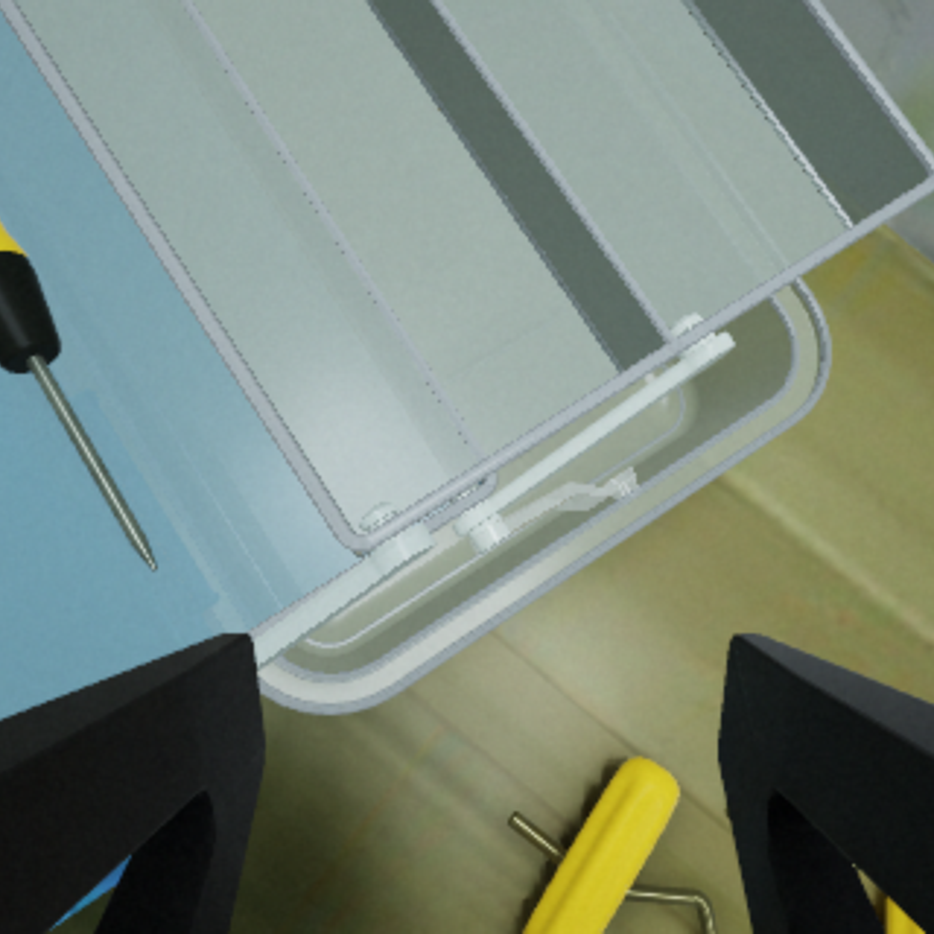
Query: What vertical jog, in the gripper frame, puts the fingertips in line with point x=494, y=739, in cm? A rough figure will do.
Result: The gripper's vertical error to point x=494, y=739, expressed in its own frame, is 11 cm down.
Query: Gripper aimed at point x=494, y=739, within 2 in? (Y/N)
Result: N
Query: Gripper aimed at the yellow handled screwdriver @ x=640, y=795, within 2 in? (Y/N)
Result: N
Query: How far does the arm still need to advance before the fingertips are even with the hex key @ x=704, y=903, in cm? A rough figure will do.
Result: About 11 cm, forward only.
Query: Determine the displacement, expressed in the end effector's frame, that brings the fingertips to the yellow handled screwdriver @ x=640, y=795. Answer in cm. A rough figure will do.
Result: Shift 4 cm right, 11 cm down and 11 cm forward.
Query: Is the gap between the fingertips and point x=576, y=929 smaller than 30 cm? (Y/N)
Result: Y
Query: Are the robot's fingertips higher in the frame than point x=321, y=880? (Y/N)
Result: Y.
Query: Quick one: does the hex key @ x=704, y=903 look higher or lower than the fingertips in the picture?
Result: The hex key @ x=704, y=903 is lower in the picture.
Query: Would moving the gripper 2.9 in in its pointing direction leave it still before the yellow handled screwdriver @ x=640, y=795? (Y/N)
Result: Y
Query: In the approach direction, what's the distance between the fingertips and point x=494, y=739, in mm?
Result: 130 mm.
